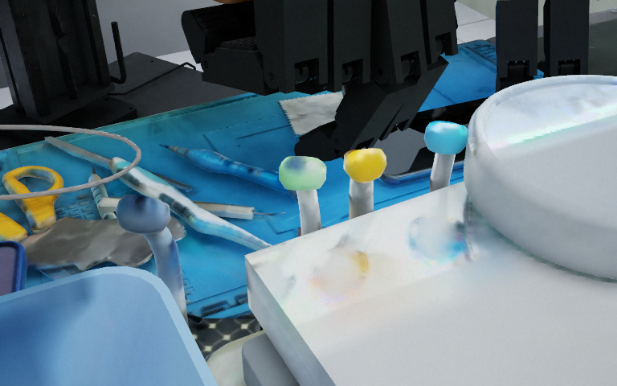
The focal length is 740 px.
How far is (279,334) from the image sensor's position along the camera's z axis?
0.832 ft

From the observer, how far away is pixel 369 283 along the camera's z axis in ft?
0.827

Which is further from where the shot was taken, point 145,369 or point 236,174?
point 236,174

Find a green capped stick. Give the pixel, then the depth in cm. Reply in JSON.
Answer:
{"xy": [293, 176], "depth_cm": 26.2}

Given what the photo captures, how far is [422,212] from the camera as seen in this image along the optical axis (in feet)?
0.932

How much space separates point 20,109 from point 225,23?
94.6 centimetres

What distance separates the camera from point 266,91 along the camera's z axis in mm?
337

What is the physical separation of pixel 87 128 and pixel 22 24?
19.1cm

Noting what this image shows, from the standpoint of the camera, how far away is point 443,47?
39.1 centimetres

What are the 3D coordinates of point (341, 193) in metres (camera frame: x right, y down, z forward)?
(0.021, 0.000, 0.469)

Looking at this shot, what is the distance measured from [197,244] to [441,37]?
17.8 centimetres

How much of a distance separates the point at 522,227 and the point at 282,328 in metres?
0.090

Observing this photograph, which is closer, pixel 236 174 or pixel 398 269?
pixel 398 269

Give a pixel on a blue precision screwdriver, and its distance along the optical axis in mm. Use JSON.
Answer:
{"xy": [194, 156], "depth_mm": 490}

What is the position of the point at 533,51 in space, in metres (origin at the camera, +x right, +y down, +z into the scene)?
(0.151, -0.094, 0.498)

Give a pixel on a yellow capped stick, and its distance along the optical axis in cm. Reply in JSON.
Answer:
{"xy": [360, 198], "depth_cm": 29.3}

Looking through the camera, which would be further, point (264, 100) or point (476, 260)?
point (264, 100)

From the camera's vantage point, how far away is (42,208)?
1.456 feet

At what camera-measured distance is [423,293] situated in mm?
248

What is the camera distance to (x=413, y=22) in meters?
0.360

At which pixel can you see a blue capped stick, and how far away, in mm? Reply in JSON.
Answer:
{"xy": [447, 137], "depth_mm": 281}
